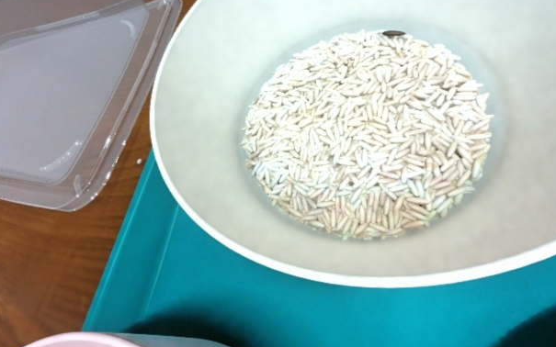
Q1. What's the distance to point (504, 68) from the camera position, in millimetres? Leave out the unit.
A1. 78

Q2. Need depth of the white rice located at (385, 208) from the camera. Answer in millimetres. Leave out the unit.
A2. 76

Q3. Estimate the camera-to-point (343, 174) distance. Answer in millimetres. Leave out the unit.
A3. 83

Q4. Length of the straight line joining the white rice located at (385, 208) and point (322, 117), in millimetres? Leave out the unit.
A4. 41

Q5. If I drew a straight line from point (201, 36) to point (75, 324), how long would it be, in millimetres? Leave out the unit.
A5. 149

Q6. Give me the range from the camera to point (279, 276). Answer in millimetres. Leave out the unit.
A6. 89

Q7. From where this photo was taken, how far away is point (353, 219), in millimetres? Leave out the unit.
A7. 79

